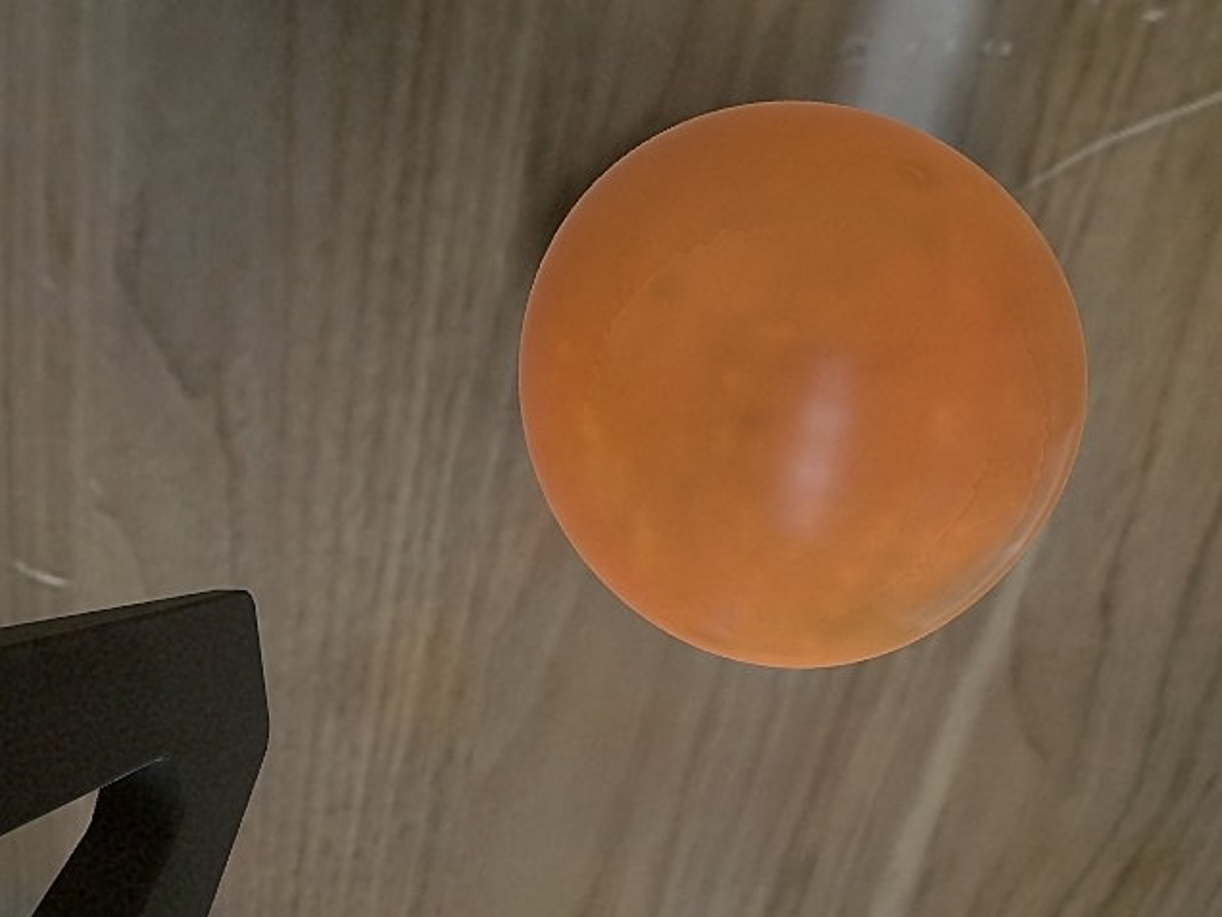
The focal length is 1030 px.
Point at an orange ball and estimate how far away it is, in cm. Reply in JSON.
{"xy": [834, 377], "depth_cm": 11.0}
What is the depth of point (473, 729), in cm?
20.8
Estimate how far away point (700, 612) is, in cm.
12.4
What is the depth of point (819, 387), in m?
0.110
